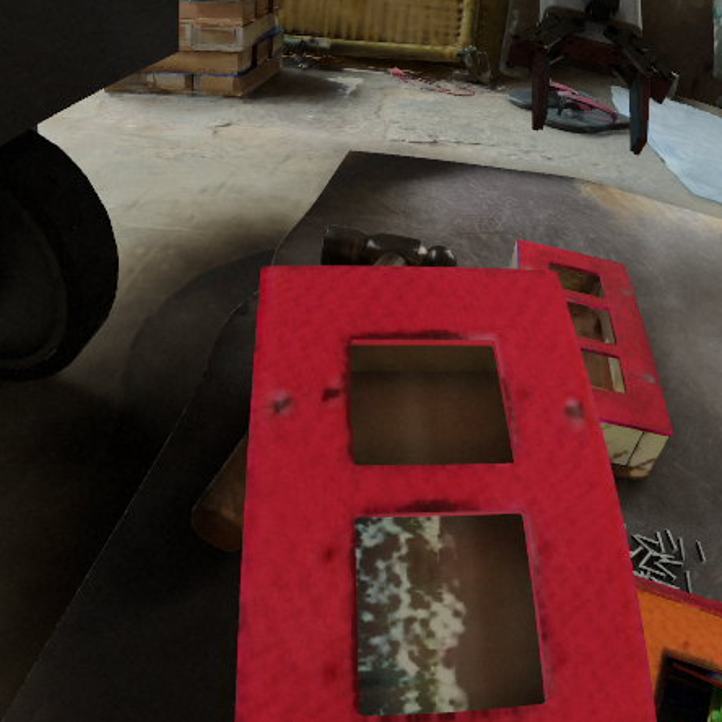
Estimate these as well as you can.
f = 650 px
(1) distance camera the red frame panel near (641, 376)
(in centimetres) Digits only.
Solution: 33.5
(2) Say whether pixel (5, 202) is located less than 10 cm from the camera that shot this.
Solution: nope
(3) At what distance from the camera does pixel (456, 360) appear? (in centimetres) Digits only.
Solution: 18.4
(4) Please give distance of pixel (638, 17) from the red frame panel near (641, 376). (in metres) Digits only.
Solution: 0.320
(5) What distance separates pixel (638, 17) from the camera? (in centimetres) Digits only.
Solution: 44.8
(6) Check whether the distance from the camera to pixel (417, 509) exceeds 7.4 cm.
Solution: yep
